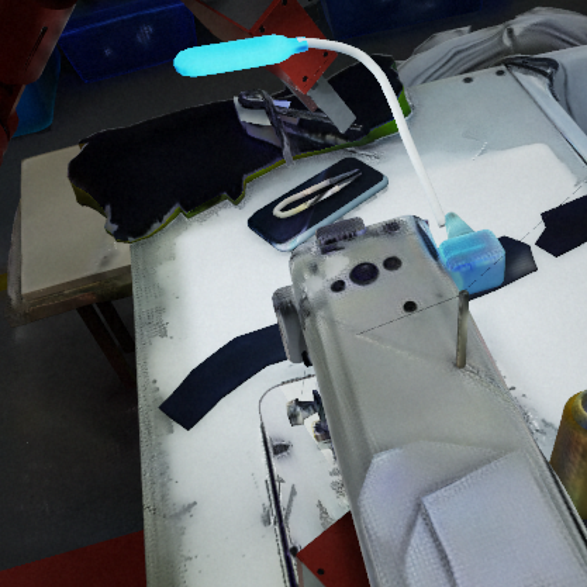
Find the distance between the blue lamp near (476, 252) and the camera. roughly 390 millimeters
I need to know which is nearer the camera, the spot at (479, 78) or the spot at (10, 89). the spot at (10, 89)
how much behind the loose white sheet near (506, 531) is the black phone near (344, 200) roughly 485 millimeters
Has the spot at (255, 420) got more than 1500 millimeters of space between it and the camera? no
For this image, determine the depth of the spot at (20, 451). roughly 1482 millimeters
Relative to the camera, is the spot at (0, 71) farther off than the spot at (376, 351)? yes
